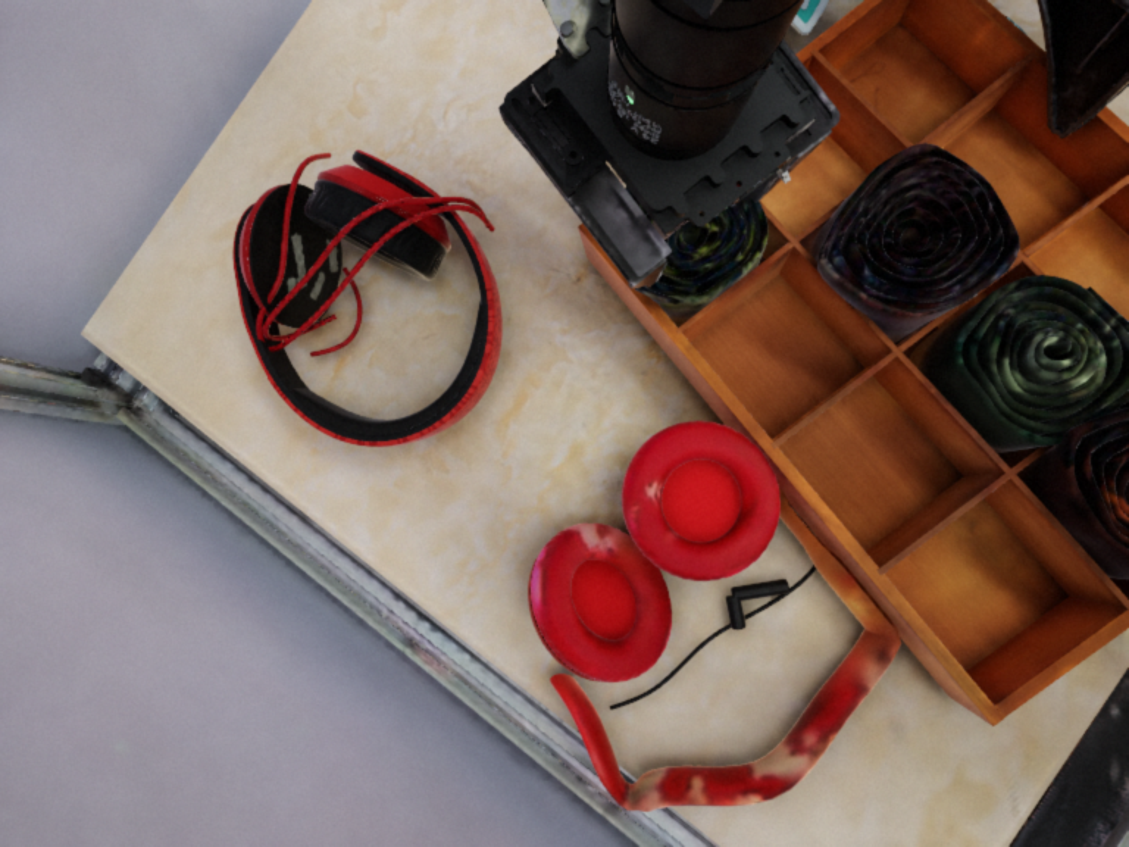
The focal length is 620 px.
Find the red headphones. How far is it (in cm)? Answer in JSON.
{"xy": [688, 524], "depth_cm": 35.2}
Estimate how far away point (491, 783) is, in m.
0.40
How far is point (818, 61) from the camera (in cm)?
36.6
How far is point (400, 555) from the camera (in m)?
0.42
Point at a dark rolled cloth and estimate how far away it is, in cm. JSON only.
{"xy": [907, 259], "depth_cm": 32.4}
